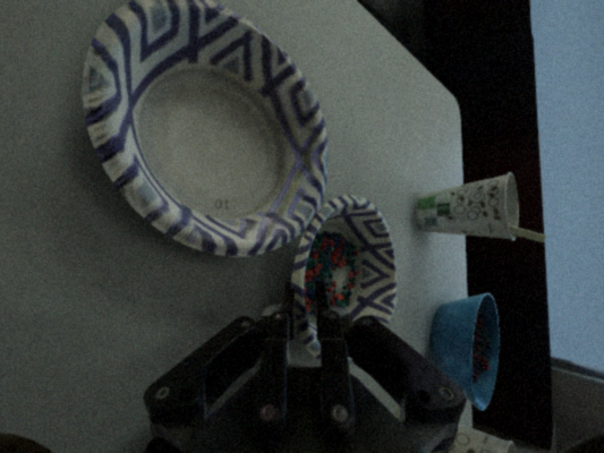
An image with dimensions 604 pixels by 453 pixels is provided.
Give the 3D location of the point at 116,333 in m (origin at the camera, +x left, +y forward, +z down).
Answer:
(0.100, 0.138, 0.058)

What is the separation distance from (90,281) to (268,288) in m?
0.11

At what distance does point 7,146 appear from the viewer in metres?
0.11

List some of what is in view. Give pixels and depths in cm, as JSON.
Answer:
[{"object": "blue bowl", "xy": [444, 327], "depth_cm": 38.9}, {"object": "empty patterned paper bowl", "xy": [254, 162], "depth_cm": 19.6}, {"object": "paper cup", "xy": [478, 208], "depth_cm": 31.2}]

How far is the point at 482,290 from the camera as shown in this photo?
943 mm

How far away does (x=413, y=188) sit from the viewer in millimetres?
385

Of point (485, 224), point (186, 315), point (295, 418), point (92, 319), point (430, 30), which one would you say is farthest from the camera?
point (430, 30)

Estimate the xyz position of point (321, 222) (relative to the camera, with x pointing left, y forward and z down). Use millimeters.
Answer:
(-15, 195, -3)

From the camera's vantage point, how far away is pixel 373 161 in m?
0.31

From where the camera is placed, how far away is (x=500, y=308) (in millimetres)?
909

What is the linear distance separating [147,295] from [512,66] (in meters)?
1.26

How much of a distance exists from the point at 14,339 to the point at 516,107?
1.25 metres

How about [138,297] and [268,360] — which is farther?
[138,297]

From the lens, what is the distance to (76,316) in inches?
5.02

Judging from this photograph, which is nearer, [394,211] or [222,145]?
[222,145]

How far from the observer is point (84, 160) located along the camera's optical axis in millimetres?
131

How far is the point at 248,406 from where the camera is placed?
0.10 m

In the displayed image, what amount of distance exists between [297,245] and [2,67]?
0.19 m
